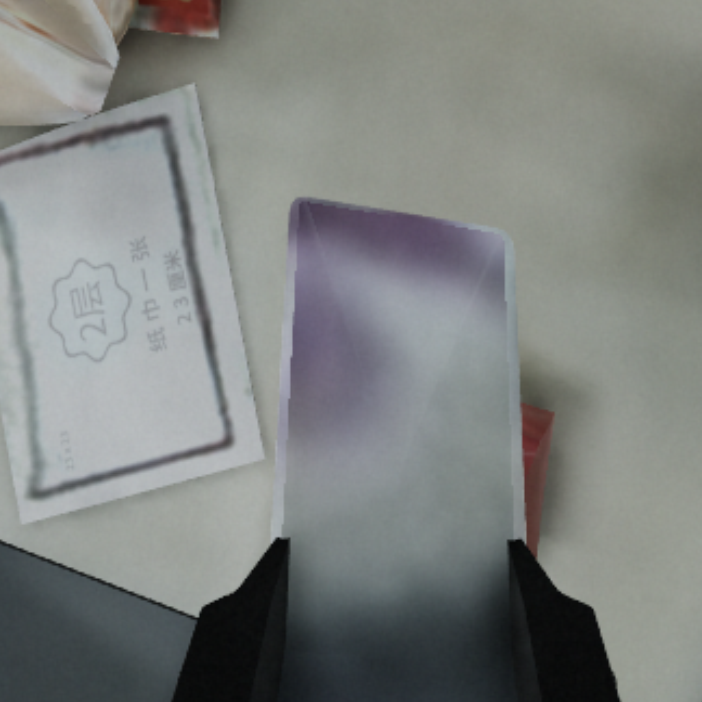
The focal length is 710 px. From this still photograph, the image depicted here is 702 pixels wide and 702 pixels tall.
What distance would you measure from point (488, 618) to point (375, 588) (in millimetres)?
24

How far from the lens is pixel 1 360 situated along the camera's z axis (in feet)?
1.17

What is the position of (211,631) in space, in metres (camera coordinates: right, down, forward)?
(-0.024, 0.049, 0.122)

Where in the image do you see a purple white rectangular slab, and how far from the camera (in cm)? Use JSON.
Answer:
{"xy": [443, 449], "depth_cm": 15.6}

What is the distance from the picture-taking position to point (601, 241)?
1.075ft

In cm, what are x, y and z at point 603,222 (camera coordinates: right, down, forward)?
(11.7, -5.8, 32.8)

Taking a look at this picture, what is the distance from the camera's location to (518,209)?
334mm

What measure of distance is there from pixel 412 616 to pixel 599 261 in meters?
0.23

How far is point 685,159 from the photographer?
0.33m

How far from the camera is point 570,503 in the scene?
31.8 centimetres

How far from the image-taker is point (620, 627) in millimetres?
309

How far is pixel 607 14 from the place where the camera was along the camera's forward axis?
0.34 m

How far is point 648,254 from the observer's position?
32.4cm

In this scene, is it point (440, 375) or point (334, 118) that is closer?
point (440, 375)

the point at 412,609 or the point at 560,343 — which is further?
the point at 560,343

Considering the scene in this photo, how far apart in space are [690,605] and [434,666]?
22.6 centimetres

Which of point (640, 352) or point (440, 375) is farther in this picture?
point (640, 352)

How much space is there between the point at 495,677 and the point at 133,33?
33.9 cm
